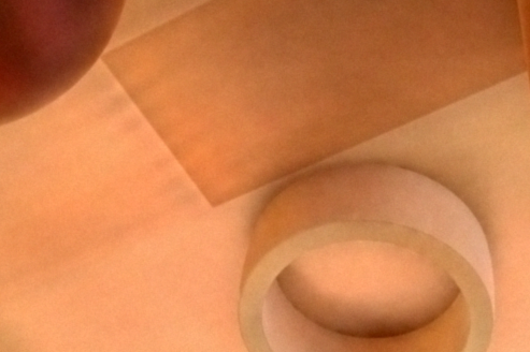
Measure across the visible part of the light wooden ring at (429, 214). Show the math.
Real span ~ 3.8 cm
Edge pixels: (240, 288), (494, 288)
Apparent span = 494 - 240 = 254 px
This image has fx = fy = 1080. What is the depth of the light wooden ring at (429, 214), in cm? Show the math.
Distance from the camera = focal length * real span / apparent span = 1080 * 3.8 / 254 = 16.2 cm
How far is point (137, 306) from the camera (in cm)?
18.6
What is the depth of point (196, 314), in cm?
18.7
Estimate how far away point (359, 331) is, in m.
0.189
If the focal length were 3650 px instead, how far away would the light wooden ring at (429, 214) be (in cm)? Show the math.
Distance from the camera = focal length * real span / apparent span = 3650 * 3.8 / 254 = 54.6 cm
